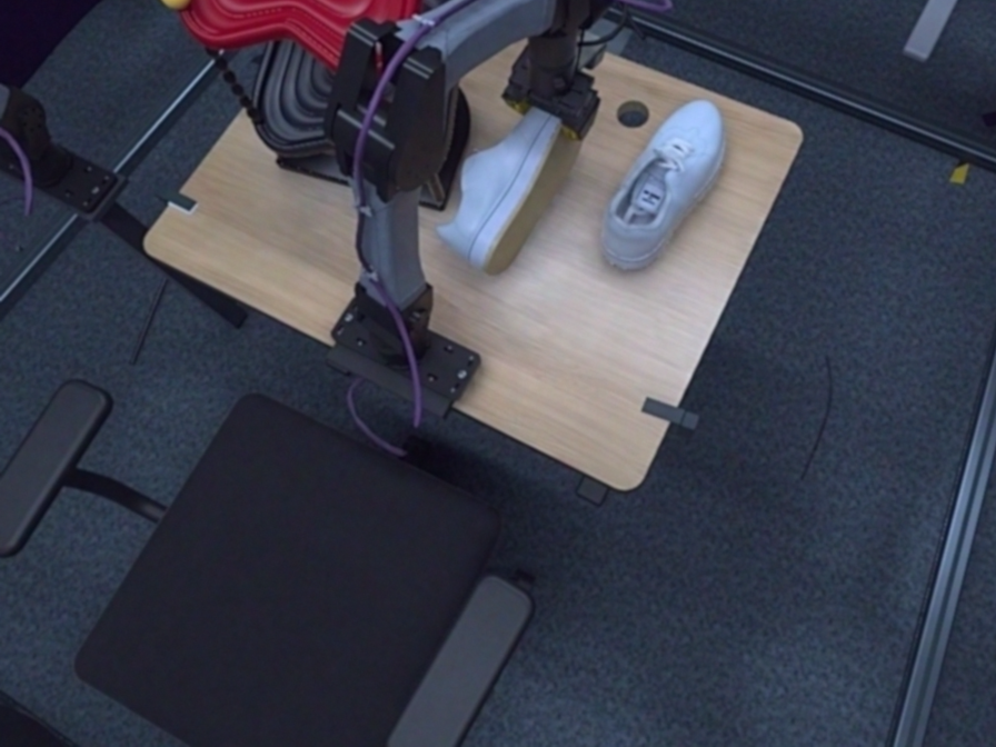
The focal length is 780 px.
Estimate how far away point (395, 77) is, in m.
0.706
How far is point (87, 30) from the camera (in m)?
2.045
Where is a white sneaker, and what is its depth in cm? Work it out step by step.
Position in the image: (510, 170)
Opposite edges: (465, 160), (544, 210)
Size in pixels = sqrt((544 - 465)^2 + (210 - 160)^2) = 93 px
Actual size: about 12.6 cm
Depth = focal length * actual size / size in pixels = 780 * 12.6 / 93 = 105.7 cm
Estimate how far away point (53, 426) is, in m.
1.019
